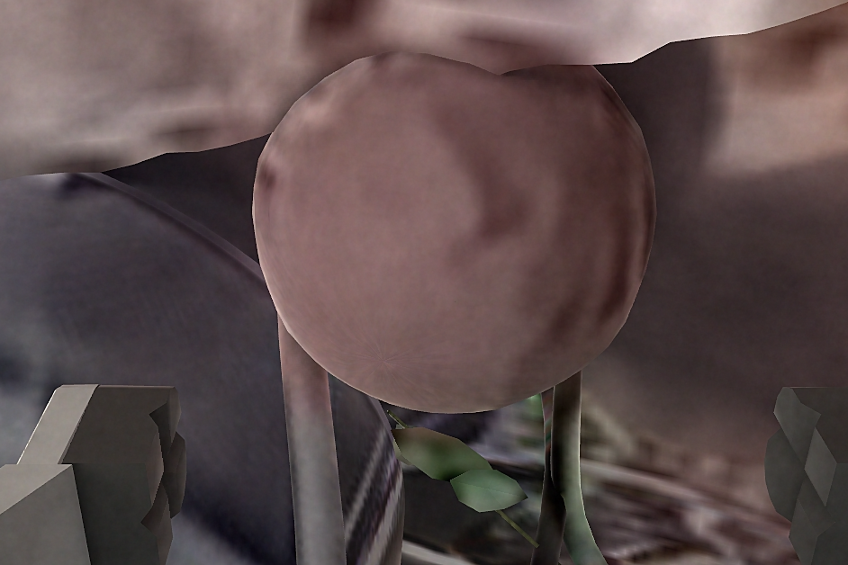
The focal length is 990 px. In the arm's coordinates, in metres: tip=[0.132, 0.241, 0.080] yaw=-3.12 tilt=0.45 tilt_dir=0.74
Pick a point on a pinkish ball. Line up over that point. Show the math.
Pinkish ball: at (437, 228)
Spot straight below the gripper: (514, 317)
Error right in the image ≈ -0.013 m
Error up in the image ≈ 0.012 m
Image right, in the arm's axes = (cos(yaw), sin(yaw)) = (cos(-3.12), sin(-3.12)) = (-1.000, -0.022)
Image up, in the arm's axes = (-sin(yaw), cos(yaw)) = (0.022, -1.000)
Move = error right × image right + error up × image up = -0.013 × (-1.000, -0.022) + 0.012 × (0.022, -1.000) = (0.013, -0.012) m
New position = tip + move = (0.132, 0.241) + (0.013, -0.012) = (0.145, 0.229) m
Length of the move = √(0.013² + (-0.012)²) = 0.018 m
Lined up before the move (within 0.02 m)? 0.018 < 0.02, so yes
